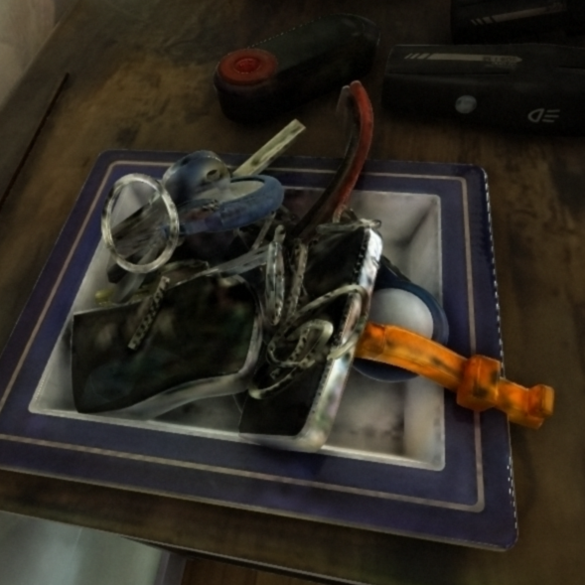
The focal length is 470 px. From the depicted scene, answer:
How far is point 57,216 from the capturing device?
0.226 m

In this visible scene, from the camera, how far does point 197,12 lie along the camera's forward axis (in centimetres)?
32.6

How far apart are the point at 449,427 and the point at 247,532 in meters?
0.071

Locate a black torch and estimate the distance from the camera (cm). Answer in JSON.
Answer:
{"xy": [512, 82], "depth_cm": 22.4}

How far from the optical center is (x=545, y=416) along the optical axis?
0.136m

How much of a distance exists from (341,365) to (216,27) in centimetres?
27.3

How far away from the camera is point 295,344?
0.143m

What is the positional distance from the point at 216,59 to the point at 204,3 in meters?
0.069

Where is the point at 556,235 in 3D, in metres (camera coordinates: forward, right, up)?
(0.211, 0.111, 0.023)

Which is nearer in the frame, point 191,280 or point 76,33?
point 191,280

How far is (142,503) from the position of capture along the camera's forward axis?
15.2 centimetres

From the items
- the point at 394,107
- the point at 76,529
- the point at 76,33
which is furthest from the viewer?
the point at 76,529

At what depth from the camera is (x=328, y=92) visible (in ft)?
0.879

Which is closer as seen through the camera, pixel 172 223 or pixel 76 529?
pixel 172 223

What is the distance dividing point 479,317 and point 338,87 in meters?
0.167

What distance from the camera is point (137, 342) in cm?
14.3

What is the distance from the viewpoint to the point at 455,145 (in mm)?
244

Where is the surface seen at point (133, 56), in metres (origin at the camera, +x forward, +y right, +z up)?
(0.301, -0.101, 0.149)
